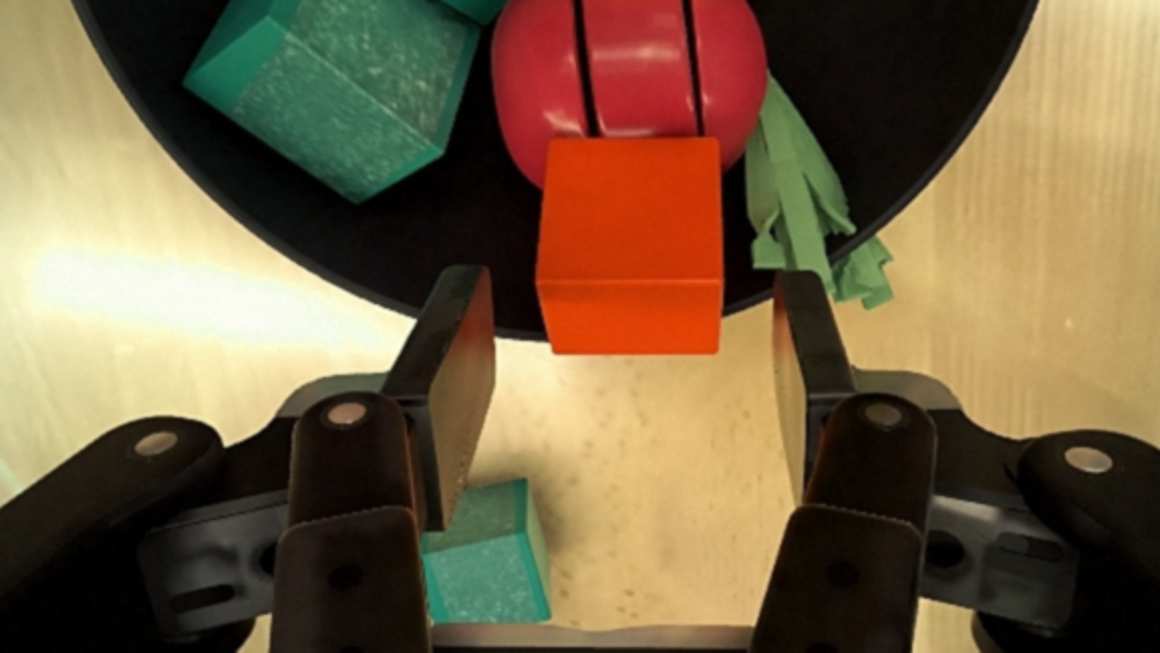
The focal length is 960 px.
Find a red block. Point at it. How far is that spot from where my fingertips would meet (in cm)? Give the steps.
Where the fingertips would meet: at (634, 312), depth ≈ 15.6 cm
Red block: at (661, 208), depth ≈ 17.3 cm
Ahead = object depth − fingertip depth = 17.3 − 15.6 = 1.7 cm
Right of the fingertips ≈ 0.4 cm
Down from the fingertips ≈ -1.7 cm
Straight-line distance = √(ahead² + right² + down²) = √(1.7² + 0.4² + (-1.7)²) = 2.4 cm
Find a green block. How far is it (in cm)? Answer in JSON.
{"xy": [333, 83], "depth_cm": 16.8}
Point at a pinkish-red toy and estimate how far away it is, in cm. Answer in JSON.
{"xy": [536, 49], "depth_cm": 18.3}
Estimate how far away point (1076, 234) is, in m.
0.277
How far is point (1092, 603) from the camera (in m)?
0.104
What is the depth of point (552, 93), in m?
0.183
